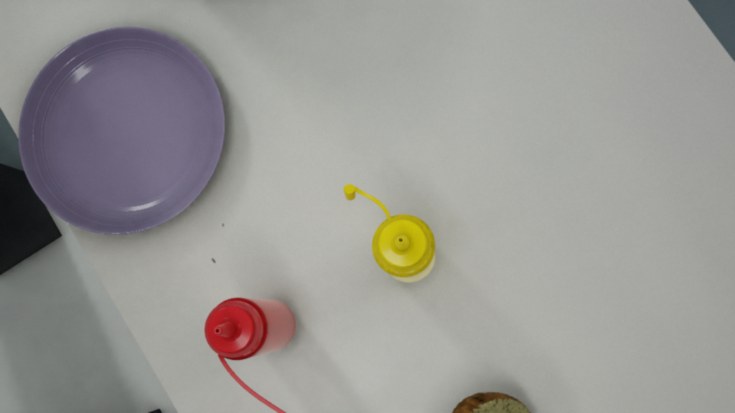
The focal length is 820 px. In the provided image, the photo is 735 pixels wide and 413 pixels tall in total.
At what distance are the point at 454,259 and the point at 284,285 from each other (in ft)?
0.516

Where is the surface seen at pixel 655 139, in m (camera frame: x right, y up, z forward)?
(0.261, 0.061, 0.740)

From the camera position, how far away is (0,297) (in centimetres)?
148.3

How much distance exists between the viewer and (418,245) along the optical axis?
593mm

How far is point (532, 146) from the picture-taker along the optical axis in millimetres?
748

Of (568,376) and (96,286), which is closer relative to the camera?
(568,376)

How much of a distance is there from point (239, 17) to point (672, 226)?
0.446 meters

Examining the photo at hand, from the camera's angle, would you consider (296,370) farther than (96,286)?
No

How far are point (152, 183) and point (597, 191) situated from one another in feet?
1.348

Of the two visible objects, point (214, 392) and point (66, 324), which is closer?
point (214, 392)

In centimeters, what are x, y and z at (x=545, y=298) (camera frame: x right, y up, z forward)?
(15.9, -8.2, 73.0)

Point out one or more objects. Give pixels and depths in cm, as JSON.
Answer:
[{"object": "red squeeze bottle", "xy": [275, 334], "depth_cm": 64.7}, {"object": "purple plate", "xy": [135, 148], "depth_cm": 77.4}]

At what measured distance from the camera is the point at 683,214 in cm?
72.9

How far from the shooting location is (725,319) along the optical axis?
0.715m

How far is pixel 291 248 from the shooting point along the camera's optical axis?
755 mm

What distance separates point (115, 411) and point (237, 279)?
2.665 ft

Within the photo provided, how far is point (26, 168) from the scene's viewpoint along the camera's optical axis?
0.758 meters

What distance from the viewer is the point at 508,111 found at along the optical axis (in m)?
0.754
